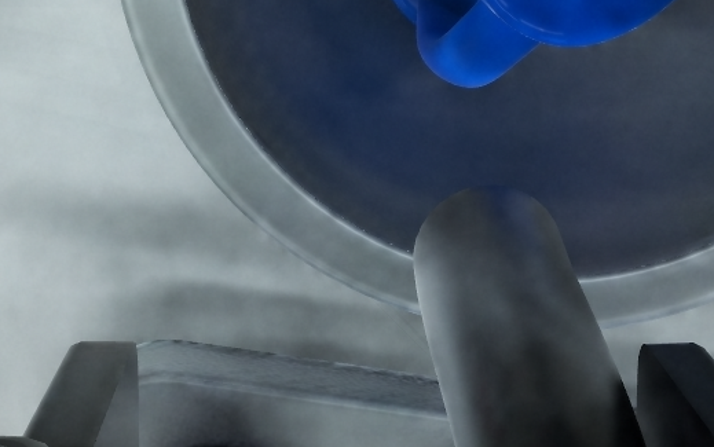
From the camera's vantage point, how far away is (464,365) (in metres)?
0.171

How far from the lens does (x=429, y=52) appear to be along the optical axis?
0.935 feet

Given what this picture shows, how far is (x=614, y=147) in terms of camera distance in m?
0.339

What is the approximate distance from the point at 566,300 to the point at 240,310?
0.447 feet

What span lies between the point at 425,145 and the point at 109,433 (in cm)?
19.3

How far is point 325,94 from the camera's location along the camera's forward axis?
331mm

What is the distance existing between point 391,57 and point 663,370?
0.188 meters

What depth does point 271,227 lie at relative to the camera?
300 mm

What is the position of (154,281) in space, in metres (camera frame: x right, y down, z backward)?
(-0.038, 0.011, -0.303)

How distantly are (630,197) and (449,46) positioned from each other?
71 mm

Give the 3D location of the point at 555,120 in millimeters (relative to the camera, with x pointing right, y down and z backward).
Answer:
(42, -22, -345)

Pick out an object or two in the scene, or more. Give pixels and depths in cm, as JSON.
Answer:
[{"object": "tap spout", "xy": [544, 355], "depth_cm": 16.6}]

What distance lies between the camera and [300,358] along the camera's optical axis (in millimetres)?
308

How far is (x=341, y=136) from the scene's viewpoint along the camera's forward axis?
12.88 inches

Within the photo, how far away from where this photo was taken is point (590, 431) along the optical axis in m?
0.159
